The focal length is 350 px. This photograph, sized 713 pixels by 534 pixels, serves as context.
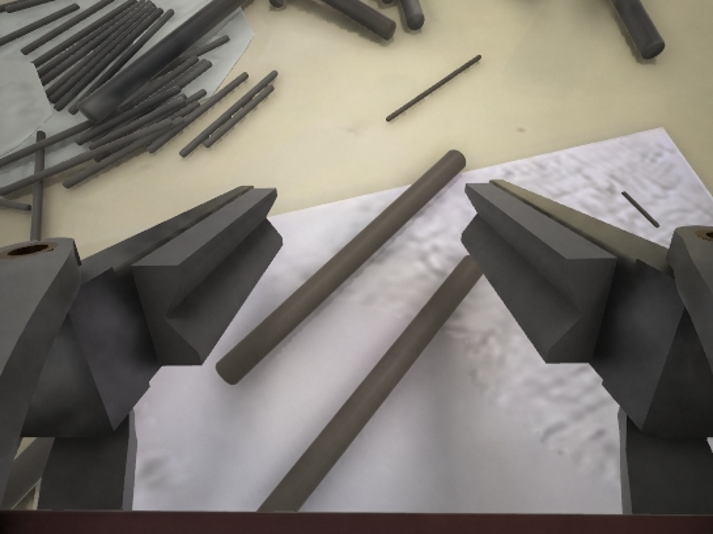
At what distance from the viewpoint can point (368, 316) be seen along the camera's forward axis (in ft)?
0.474

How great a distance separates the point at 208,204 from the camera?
8.8cm

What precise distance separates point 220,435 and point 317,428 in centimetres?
3.5

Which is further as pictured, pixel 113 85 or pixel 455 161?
pixel 113 85

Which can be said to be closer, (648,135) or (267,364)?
(267,364)

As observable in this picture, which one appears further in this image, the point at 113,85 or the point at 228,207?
the point at 113,85

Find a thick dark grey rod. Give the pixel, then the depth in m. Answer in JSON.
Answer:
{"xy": [96, 102], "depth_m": 0.178}

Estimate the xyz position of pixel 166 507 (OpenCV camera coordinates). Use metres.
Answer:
(-0.064, 0.081, 0.124)

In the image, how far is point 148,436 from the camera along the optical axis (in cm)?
13.3

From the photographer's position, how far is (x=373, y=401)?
12.4 cm

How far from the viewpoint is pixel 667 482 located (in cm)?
4.3

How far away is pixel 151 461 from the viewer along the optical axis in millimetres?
130

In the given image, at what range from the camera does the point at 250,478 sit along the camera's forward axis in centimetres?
12.6

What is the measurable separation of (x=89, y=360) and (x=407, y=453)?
109 millimetres

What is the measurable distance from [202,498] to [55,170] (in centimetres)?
16.6

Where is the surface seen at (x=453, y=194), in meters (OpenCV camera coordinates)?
(0.045, -0.034, 0.163)

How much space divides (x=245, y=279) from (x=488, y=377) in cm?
9.8

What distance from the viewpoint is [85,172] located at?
0.175m
